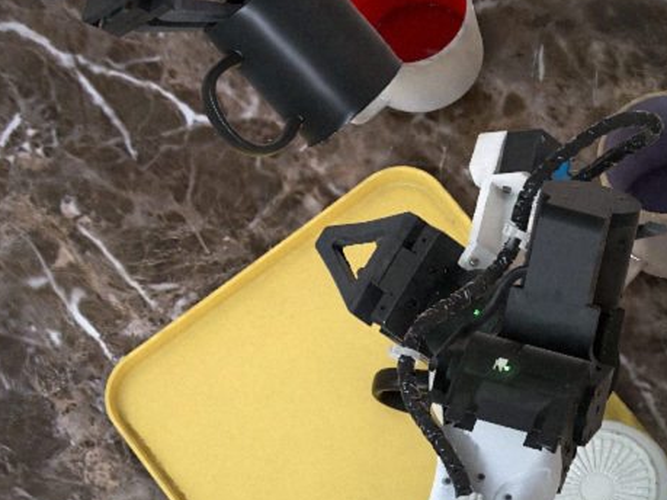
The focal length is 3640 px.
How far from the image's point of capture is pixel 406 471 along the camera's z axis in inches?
92.53

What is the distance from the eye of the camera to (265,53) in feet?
7.34

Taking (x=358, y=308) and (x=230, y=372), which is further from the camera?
(x=230, y=372)

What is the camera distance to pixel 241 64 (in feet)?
7.39

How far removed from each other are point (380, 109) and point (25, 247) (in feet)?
0.84

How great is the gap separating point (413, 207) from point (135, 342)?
0.673 feet

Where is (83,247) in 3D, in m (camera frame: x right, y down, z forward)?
(-0.168, -0.001, 2.444)

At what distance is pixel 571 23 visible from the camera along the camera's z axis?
2.45 metres

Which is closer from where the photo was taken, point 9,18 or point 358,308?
point 358,308

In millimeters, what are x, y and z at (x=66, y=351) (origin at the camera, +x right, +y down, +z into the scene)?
(-178, 67, 2418)

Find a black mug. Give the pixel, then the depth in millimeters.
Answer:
(308,69), 2237 millimeters

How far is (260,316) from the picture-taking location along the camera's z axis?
2.40m

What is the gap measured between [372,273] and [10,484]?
0.42 meters

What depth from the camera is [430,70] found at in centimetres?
237.8

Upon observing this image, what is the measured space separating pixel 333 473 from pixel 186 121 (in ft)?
0.90

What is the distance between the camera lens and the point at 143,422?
2.39m

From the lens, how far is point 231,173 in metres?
2.45

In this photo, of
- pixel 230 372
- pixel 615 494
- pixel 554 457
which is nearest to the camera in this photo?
pixel 554 457
